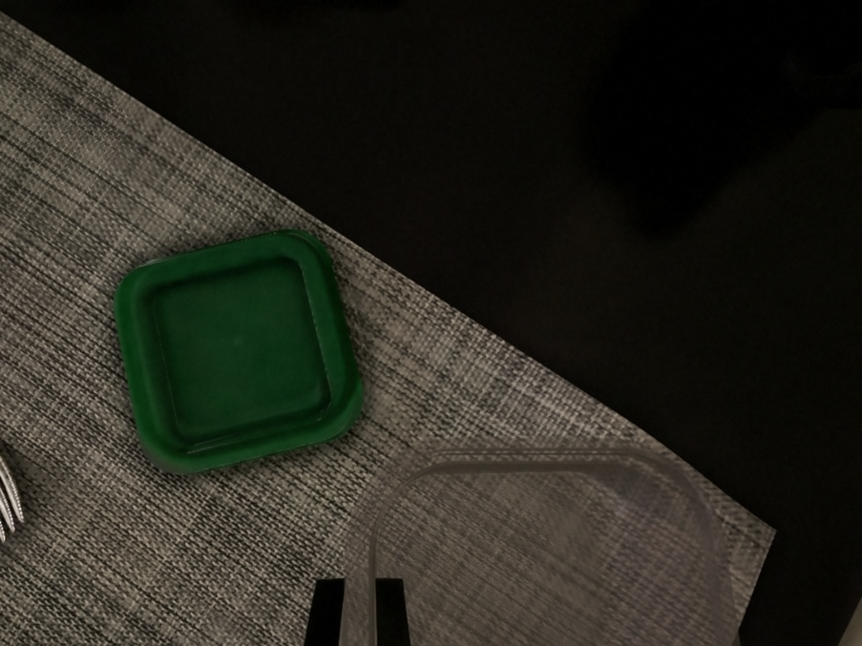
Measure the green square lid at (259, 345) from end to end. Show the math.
Real size: about 8.8 cm
Edges: (126, 378), (346, 325)
Size in the image = sqrt((346 - 126)^2 + (378 - 325)^2) = 226 px
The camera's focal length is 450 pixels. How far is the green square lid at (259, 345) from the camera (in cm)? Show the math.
Depth = focal length * real size / size in the image = 450 * 8.8 / 226 = 17.5 cm
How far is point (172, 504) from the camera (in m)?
0.177
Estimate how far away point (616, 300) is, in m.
0.188
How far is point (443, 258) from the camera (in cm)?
18.9
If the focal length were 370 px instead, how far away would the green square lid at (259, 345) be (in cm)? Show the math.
Depth = focal length * real size / size in the image = 370 * 8.8 / 226 = 14.4 cm
